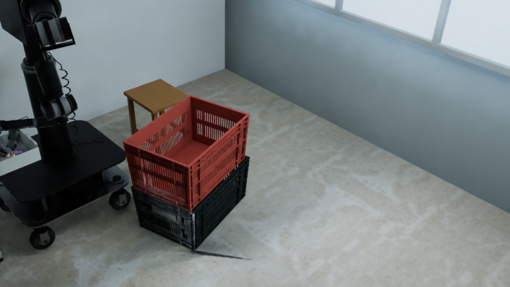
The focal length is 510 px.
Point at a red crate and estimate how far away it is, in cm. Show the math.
Location: (186, 163)
Endpoints: (142, 190), (227, 107)
Apparent span = √((227 - 142)² + (190 - 107)²) = 119 px
Real span ≈ 68.4 cm
Depth = focal length × real span / apparent span = 510 × 68.4 / 119 = 293.1 cm
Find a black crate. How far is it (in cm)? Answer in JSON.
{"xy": [170, 214], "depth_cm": 278.6}
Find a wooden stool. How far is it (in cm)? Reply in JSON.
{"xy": [157, 97], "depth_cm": 333.7}
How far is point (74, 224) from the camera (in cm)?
298.9
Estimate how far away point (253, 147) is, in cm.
370.5
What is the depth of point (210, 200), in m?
2.803
